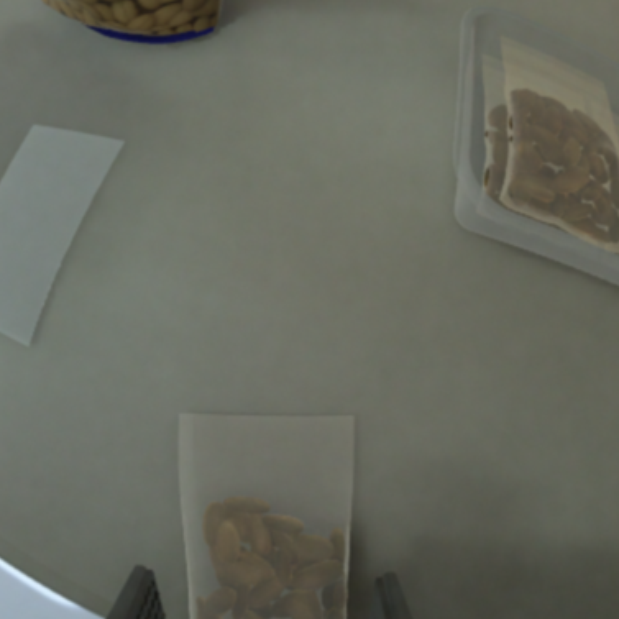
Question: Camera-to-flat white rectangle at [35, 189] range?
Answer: 16.0 centimeters

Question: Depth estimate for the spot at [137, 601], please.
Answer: 9.1 centimeters

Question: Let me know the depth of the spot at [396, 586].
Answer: 10.1 centimeters

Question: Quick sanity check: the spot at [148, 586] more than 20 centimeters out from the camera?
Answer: nope

